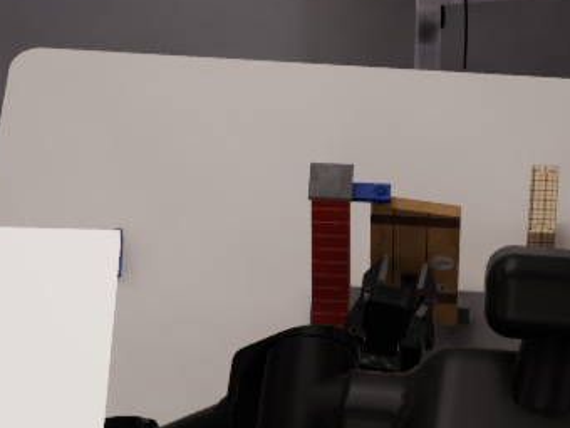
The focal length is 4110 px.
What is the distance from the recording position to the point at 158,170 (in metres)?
4.718

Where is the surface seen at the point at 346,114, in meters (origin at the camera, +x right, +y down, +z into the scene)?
(0.071, -0.115, 4.771)

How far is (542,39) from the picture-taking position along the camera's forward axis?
5.914 meters

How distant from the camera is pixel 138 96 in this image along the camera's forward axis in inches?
188.69

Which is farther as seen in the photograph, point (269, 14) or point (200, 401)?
point (269, 14)

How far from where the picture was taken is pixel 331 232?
4.405m

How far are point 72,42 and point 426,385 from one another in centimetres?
222.1

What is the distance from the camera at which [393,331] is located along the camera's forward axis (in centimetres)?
424.8

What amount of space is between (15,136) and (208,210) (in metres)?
0.252

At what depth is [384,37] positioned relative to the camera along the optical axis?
5.919 m

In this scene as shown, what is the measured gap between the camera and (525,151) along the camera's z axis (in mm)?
4731

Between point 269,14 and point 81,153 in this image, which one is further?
point 269,14

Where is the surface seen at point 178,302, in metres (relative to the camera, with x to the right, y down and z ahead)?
(-0.119, 0.099, 4.591)

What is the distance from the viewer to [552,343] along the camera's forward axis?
147.36 inches

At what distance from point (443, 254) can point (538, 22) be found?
5.064 feet

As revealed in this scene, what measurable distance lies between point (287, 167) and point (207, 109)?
5.07 inches
